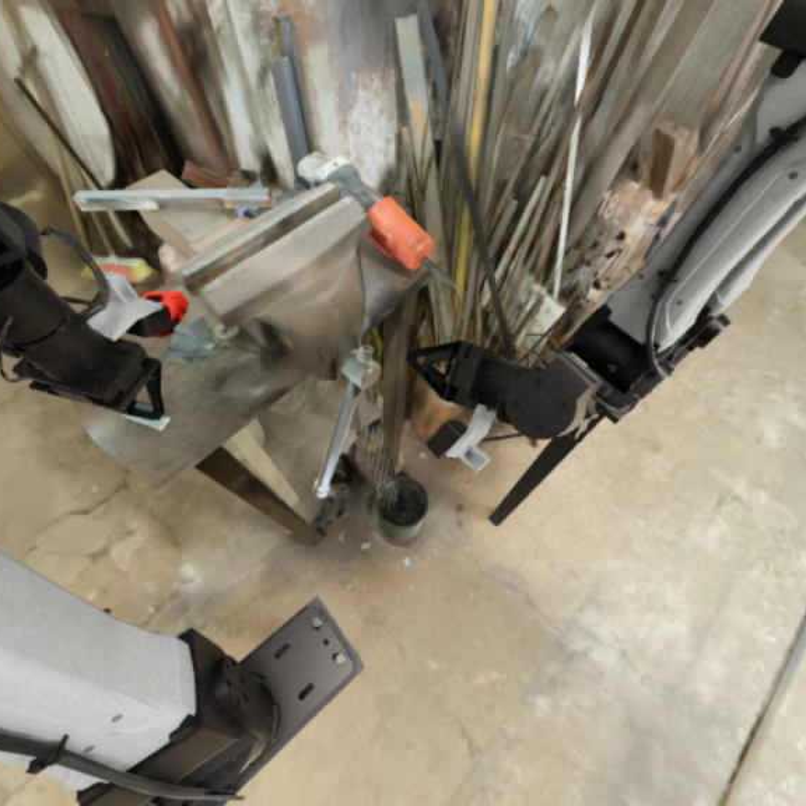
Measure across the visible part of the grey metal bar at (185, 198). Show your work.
Real size ≈ 26.6 cm
Endpoints: (74, 201), (274, 197)
Size in pixels = √((274 − 74)² + (201 − 197)²) = 200 px
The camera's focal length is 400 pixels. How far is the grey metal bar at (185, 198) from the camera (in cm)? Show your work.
Distance = focal length × real size / size in pixels = 400 × 26.6 / 200 = 53.2 cm
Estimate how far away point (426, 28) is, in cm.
63.8
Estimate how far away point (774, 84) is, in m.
0.216
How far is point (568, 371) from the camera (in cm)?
31.1
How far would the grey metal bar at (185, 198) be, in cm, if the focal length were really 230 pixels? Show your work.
Distance = focal length × real size / size in pixels = 230 × 26.6 / 200 = 30.6 cm
